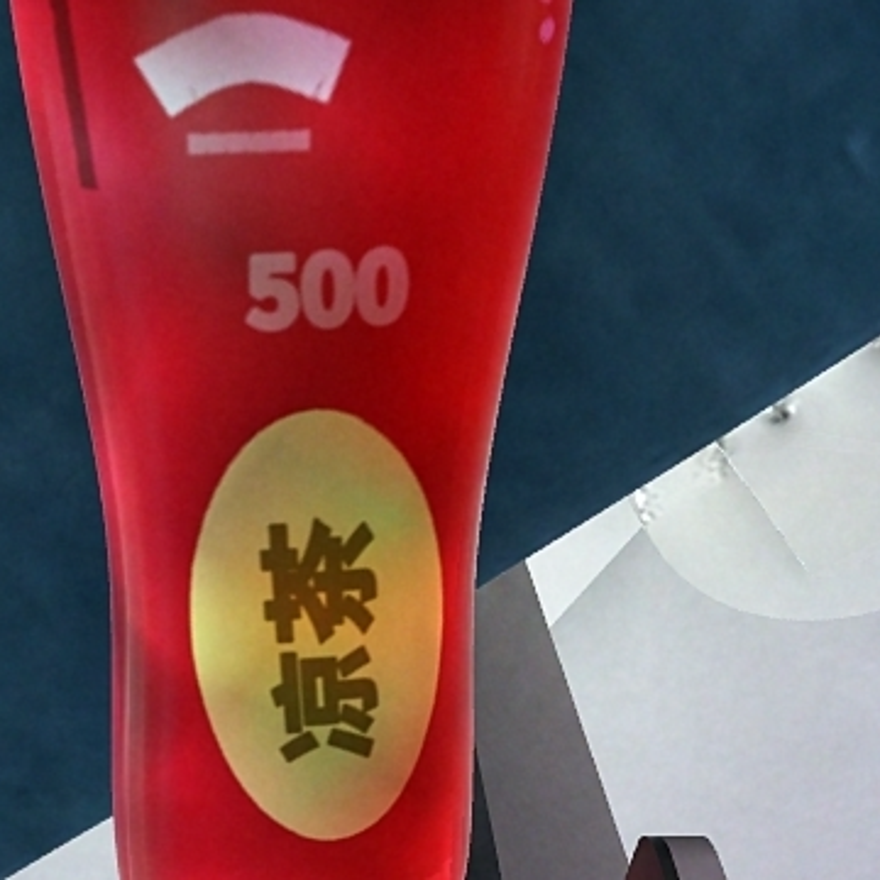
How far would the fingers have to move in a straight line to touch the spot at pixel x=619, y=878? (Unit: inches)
roughly 13.0 inches

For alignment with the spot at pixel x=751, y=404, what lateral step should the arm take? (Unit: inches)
right by 3.4 inches

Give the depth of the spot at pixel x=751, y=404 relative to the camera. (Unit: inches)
roughly 7.0 inches

